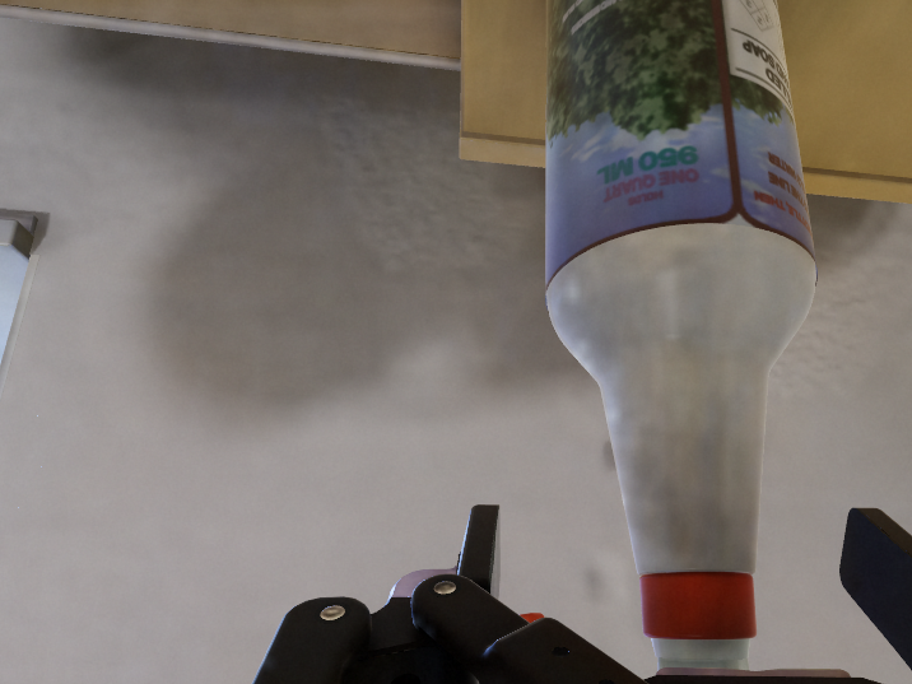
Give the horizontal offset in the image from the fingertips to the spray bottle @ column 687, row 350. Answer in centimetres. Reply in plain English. The arm's lateral step to align the jaws with the spray bottle @ column 687, row 350 is 0.7cm right.
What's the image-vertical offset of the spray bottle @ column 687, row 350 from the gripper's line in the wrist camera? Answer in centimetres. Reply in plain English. Viewed through the wrist-mounted camera, the spray bottle @ column 687, row 350 is displaced vertically from the gripper's boresight by 4.3cm up.
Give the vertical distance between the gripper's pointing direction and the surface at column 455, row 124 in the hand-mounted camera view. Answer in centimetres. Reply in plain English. In the tool frame, the surface at column 455, row 124's up/down displacement from the approach line is 15.0cm up.
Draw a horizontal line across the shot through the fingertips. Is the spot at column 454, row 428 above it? Yes.
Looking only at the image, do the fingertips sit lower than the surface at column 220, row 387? Yes.
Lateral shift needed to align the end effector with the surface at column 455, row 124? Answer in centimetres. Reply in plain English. To line the gripper up with the surface at column 455, row 124, it needs to move 9.7cm left.
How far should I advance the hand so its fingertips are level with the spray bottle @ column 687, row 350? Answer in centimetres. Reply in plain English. Projected onto the approach axis, the distance from the fingertips to the spray bottle @ column 687, row 350 comes to 1.4cm.
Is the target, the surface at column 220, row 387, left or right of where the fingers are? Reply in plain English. For alignment with the surface at column 220, row 387, the direction of travel is left.
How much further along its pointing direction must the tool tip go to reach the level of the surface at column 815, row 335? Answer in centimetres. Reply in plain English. The forward distance from the fingertips along the gripper's pointing direction to the surface at column 815, row 335 is 29.7cm.
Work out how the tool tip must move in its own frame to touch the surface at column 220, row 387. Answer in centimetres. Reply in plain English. The hand-frame displacement from the fingertips to the surface at column 220, row 387 is 22.5cm left, 1.5cm down and 20.7cm forward.
